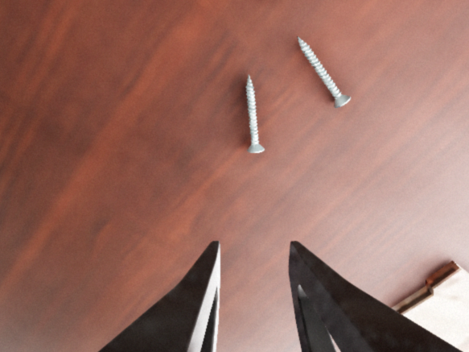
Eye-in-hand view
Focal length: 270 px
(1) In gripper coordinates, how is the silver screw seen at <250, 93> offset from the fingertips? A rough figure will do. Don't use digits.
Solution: left by zero centimetres, up by six centimetres, forward by three centimetres
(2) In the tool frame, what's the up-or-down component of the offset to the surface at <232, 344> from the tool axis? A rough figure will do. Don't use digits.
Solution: down by ten centimetres
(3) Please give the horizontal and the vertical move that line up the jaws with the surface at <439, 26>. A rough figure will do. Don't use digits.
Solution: right by eight centimetres, up by eight centimetres
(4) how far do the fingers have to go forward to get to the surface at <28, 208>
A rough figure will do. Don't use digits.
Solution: four centimetres
